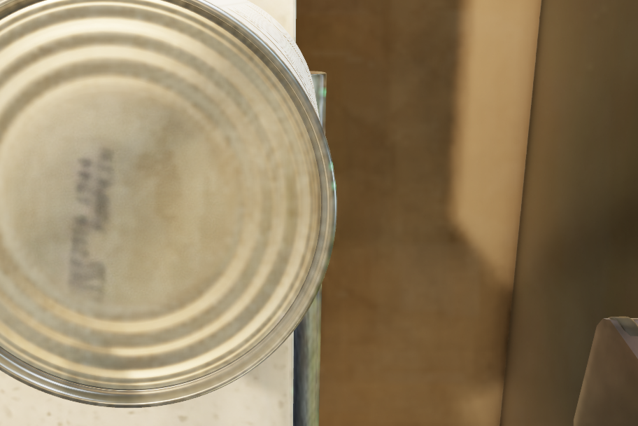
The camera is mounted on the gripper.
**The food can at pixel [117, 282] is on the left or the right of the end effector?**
left

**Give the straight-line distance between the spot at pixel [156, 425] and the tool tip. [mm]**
~170 millimeters

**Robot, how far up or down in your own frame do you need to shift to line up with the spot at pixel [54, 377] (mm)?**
down by 24 millimeters

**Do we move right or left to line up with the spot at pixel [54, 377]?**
left

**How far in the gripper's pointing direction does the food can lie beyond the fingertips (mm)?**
~20 millimeters

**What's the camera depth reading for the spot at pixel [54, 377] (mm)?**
~136 millimeters

